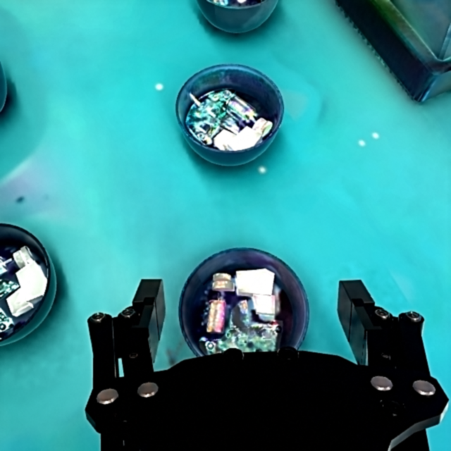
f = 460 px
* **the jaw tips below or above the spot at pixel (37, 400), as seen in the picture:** Above.
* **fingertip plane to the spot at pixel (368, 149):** 4.9 inches.
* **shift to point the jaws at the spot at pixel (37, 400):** Left 4.1 inches / down 2.9 inches.
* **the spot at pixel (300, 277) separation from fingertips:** 3.1 inches.
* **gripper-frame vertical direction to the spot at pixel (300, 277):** Down.
